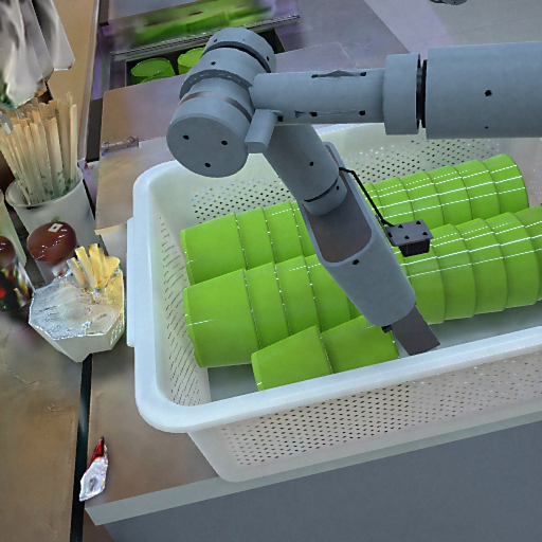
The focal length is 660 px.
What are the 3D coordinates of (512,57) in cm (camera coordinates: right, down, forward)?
(13.1, -11.5, 35.7)

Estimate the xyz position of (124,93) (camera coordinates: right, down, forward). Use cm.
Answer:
(-26.3, -31.8, 118.9)

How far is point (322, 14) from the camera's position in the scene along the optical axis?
1.59 meters

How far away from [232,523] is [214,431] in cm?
23.2

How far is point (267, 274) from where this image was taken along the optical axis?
72.4 centimetres

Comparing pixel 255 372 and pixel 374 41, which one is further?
pixel 374 41

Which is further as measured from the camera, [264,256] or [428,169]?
[428,169]

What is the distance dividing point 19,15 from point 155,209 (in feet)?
0.95

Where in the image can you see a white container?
(78, 300)

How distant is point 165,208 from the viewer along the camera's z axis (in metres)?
0.85

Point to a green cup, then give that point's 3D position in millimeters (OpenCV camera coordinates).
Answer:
(521, 290), at (272, 21, 720)

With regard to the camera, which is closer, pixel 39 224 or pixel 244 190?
pixel 244 190

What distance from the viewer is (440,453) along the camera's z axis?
0.74m

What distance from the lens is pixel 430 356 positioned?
0.54 meters

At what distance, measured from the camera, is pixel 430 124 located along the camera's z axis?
37.7 centimetres

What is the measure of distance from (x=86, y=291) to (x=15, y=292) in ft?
0.50

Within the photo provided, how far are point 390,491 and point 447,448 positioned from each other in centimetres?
9.1

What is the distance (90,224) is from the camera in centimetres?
99.5

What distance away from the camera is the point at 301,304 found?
705 mm
